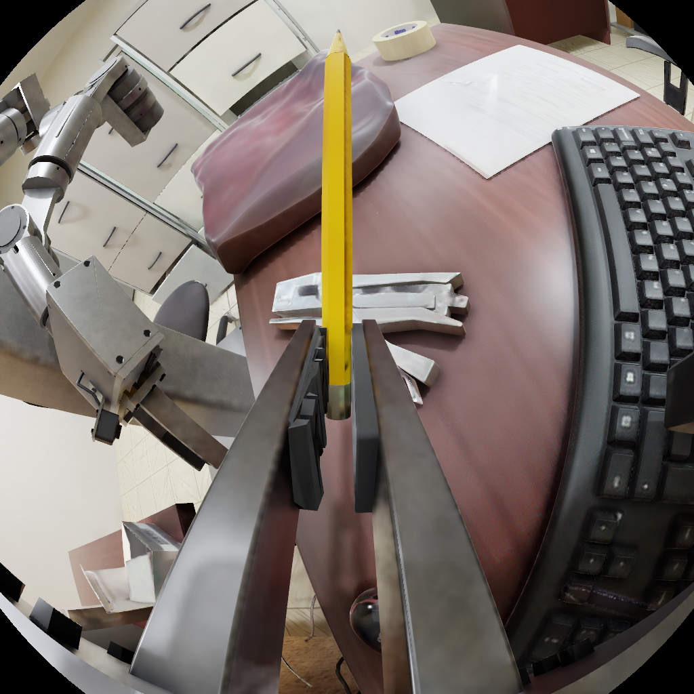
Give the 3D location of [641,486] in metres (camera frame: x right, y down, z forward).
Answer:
(0.149, 0.071, 0.087)

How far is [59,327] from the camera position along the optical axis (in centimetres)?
13.9

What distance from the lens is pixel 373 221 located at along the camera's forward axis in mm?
262

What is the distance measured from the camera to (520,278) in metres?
0.18

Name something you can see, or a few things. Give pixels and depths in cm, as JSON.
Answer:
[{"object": "white form", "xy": [514, 120], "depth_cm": 21.1}, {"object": "off-white cabinet drawer", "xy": [231, 61], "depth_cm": 70.3}, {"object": "yellow pencil", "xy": [337, 251], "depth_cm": 7.1}]

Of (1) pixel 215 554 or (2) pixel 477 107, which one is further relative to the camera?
(2) pixel 477 107

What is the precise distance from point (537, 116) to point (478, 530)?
14.71 inches

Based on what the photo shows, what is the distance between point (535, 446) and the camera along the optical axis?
15.0cm

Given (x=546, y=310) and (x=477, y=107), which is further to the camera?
(x=477, y=107)

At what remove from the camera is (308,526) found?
207mm

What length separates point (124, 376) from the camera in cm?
14.3

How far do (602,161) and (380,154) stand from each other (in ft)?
0.70

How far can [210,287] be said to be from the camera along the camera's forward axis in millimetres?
1600

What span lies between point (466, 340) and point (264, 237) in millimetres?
231

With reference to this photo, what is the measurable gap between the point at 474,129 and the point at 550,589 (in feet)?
1.26

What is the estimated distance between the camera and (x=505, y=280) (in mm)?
187

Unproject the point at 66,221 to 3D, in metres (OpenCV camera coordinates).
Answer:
(-1.363, -0.610, 0.901)

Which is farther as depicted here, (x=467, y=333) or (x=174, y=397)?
(x=174, y=397)
